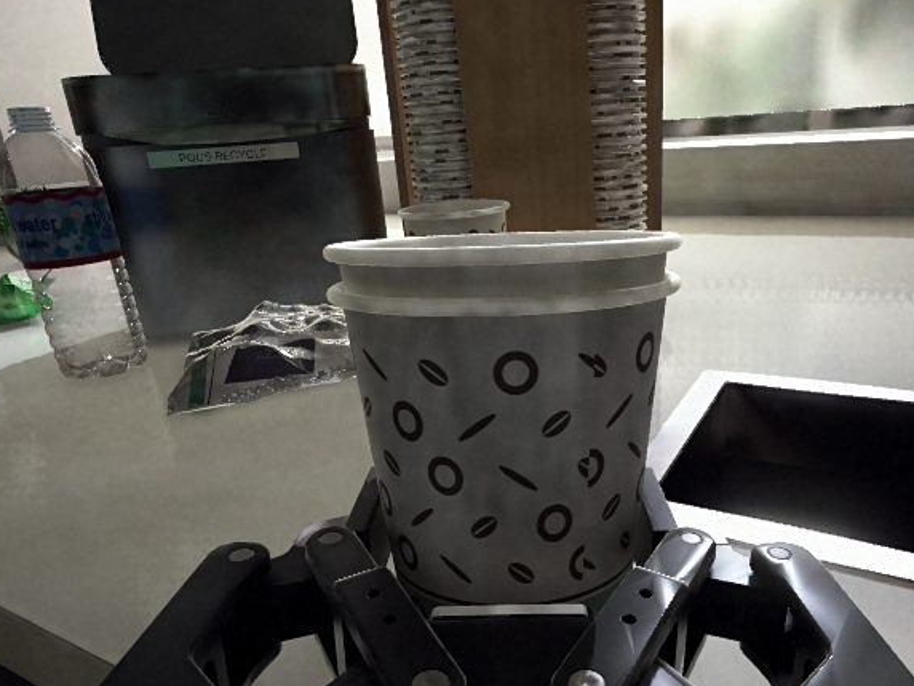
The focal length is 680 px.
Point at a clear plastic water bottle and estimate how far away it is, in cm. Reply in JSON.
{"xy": [50, 223], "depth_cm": 47.2}
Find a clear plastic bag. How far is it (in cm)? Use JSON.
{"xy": [307, 336], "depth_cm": 51.1}
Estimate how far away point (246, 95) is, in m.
0.560
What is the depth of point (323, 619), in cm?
15.7
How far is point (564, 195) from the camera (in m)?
0.519
